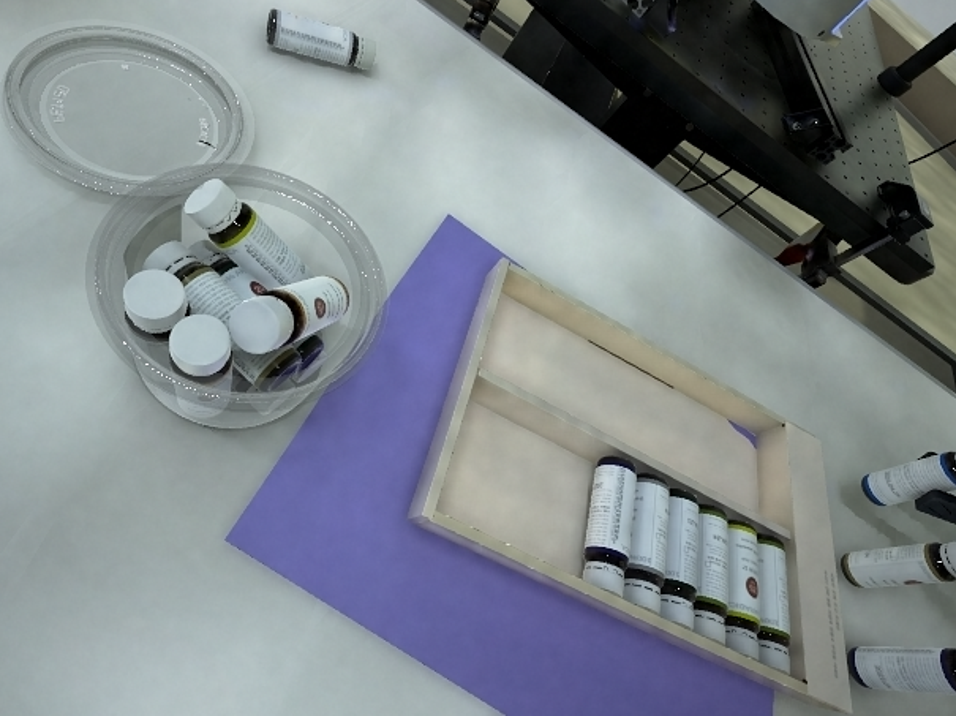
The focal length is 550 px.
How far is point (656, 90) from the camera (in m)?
0.57
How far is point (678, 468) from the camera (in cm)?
38.3
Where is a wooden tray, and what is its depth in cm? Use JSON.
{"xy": [509, 421], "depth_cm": 34.3}
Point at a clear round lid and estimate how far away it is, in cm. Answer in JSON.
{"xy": [155, 114], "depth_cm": 33.7}
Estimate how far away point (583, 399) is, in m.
0.38
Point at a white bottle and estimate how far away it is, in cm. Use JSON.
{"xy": [925, 470], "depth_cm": 38.3}
